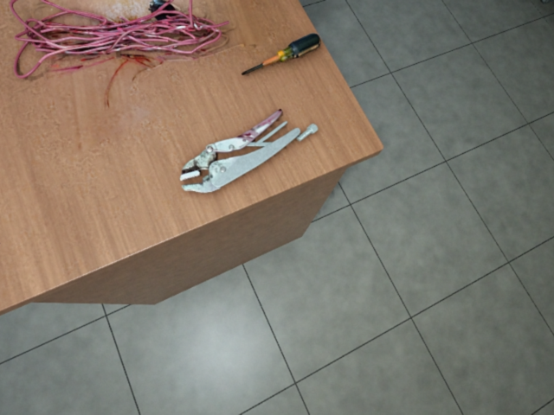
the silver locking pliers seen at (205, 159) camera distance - 494 mm
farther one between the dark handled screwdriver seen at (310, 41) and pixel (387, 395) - pixel (387, 395)
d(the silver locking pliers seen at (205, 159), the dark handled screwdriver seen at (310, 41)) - 260 mm
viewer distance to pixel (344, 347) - 1138 mm
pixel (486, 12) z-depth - 1606 mm
